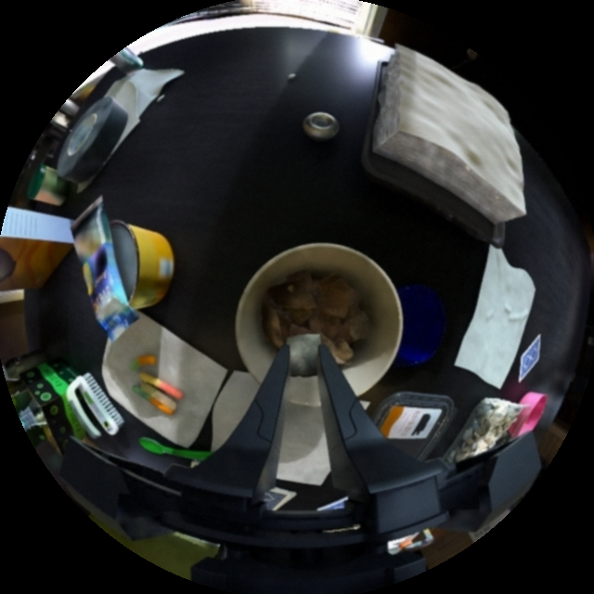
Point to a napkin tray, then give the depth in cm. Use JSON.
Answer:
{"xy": [375, 172], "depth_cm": 15.2}

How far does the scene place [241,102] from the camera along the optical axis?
0.173m

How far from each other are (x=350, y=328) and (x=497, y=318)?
0.242 metres

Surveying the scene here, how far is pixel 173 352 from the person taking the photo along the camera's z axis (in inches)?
7.69

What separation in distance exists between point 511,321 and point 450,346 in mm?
144

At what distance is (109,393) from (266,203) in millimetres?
341

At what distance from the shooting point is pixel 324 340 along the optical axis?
153 mm

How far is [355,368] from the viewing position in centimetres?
15.8

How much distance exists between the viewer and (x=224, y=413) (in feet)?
0.663

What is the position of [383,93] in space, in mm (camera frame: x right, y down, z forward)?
(98, -230, 140)

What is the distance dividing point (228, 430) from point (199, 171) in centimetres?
29.8

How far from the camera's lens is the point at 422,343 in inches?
7.44

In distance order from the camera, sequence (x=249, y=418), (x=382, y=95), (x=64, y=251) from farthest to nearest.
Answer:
(x=64, y=251), (x=382, y=95), (x=249, y=418)

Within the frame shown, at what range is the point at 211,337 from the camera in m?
0.197

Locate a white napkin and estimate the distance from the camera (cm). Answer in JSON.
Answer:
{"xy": [121, 140], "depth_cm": 17.1}

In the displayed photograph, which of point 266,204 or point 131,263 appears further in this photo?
point 266,204

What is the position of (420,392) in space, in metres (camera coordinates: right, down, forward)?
(0.150, 0.116, 0.205)

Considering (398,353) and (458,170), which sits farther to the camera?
(398,353)

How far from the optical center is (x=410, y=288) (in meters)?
0.181
